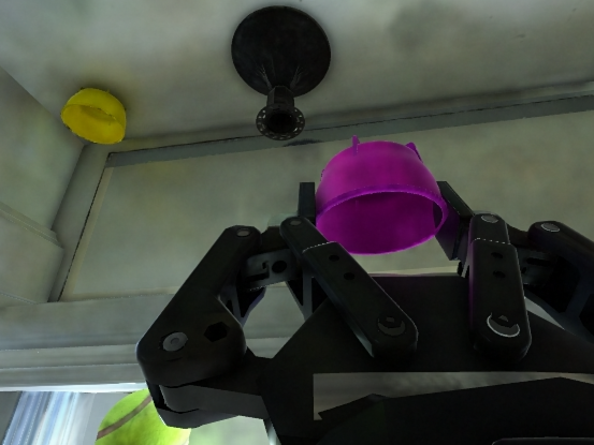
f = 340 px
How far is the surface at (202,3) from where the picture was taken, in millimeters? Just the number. 296
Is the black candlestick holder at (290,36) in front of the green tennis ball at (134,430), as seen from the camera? No.
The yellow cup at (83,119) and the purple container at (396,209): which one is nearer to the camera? purple container
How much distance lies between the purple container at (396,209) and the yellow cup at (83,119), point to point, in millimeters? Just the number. 377
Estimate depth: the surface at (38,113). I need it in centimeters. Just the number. 39.1
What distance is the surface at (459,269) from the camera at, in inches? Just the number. 5.2
